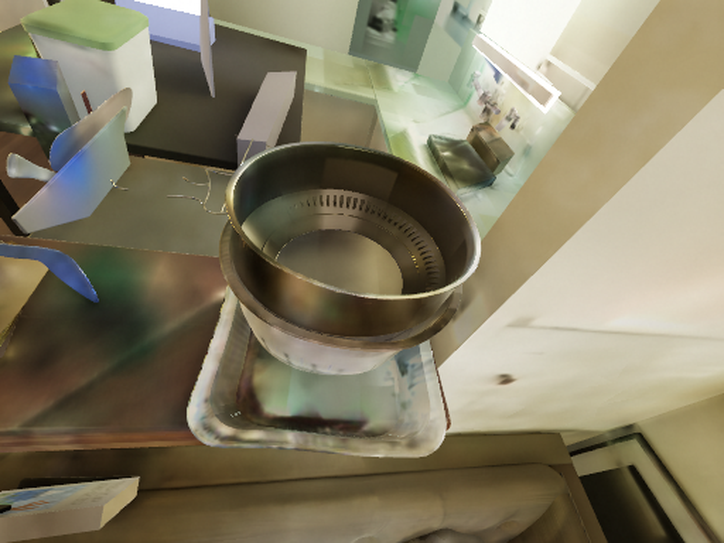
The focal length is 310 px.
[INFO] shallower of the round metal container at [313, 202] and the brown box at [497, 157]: the round metal container
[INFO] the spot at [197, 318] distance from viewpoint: 41.5 cm
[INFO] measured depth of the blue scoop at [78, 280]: 37.7 cm
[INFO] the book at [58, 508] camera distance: 40.9 cm
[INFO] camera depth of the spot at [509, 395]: 58.6 cm
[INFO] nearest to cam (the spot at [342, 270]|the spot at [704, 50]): the spot at [704, 50]
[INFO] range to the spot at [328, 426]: 36.2 cm
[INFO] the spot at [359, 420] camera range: 38.1 cm
